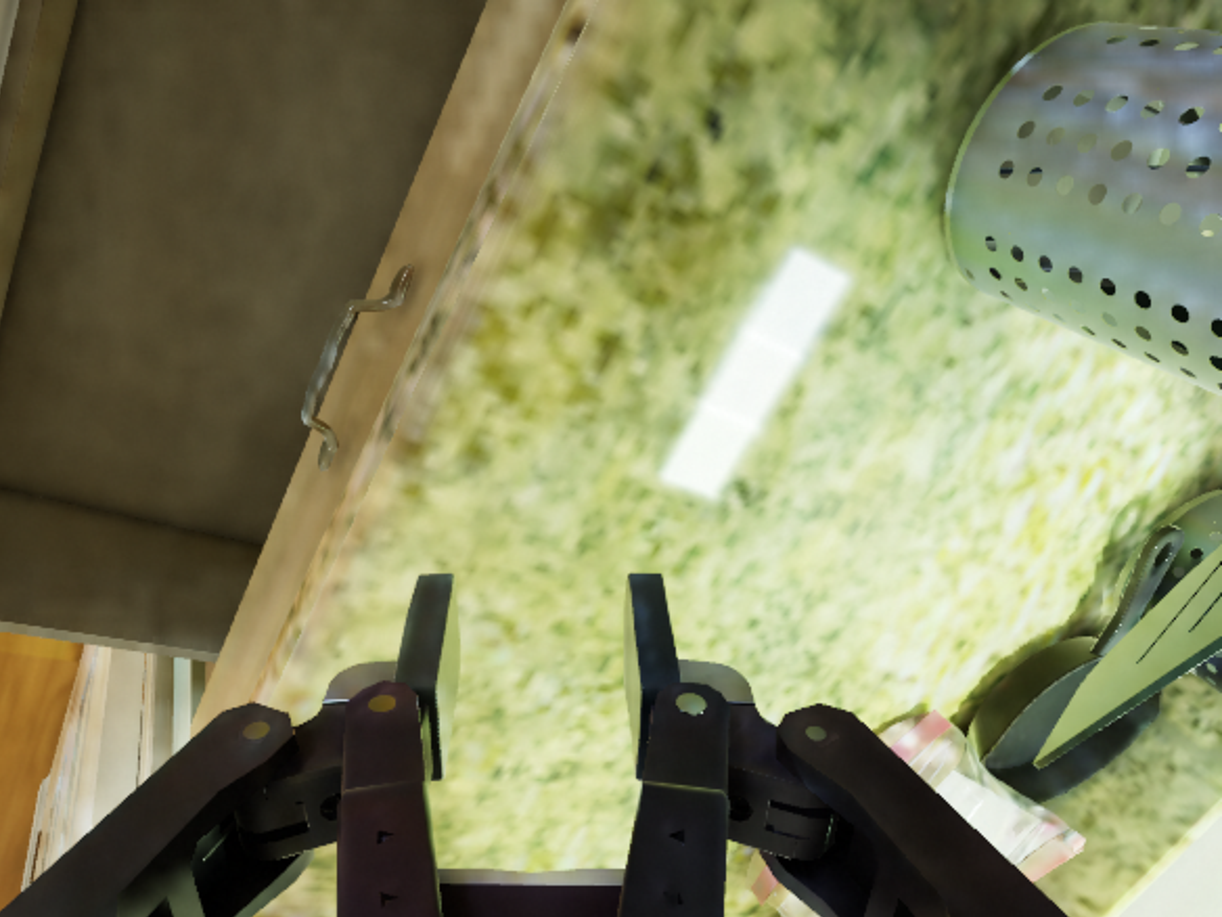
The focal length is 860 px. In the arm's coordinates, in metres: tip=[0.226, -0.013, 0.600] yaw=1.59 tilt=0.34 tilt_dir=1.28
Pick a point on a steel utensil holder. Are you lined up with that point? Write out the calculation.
Steel utensil holder: at (1101, 147)
Spot straight below the gripper: (295, 126)
Offset right in the image ≈ 0.260 m
Offset up in the image ≈ 0.054 m (measured parallel to the ground, though from here the point appears below the landing spot)
Image right, in the arm's axes = (cos(yaw), sin(yaw)) = (cos(1.59), sin(1.59)) = (-0.019, 1.000)
Image up, in the arm's axes = (-sin(yaw), cos(yaw)) = (-1.000, -0.019)
Move = offset right × image right + offset up × image up = 0.260 × (-0.019, 1.000) + 0.054 × (-1.000, -0.019) = (-0.059, 0.259) m
Target = tip + move = (0.226, -0.013) + (-0.059, 0.259) = (0.167, 0.246) m
Distance to move = √((-0.059)² + 0.259²) = 0.266 m
Lined up (within 0.02 m)? 0.266 ≥ 0.02, so no
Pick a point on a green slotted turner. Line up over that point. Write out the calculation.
Green slotted turner: at (1141, 668)
Spot straight below the gripper: (295, 126)
Offset right in the image ≈ 0.189 m
Offset up in the image ≈ -0.068 m
Image right, in the arm's axes = (cos(yaw), sin(yaw)) = (cos(1.59), sin(1.59)) = (-0.019, 1.000)
Image up, in the arm's axes = (-sin(yaw), cos(yaw)) = (-1.000, -0.019)
Move = offset right × image right + offset up × image up = 0.189 × (-0.019, 1.000) + (-0.068) × (-1.000, -0.019) = (0.064, 0.190) m
Target = tip + move = (0.226, -0.013) + (0.064, 0.190) = (0.290, 0.177) m
Distance to move = √(0.064² + 0.190²) = 0.200 m
Already lined up (within 0.02 m)? 0.200 ≥ 0.02, so no
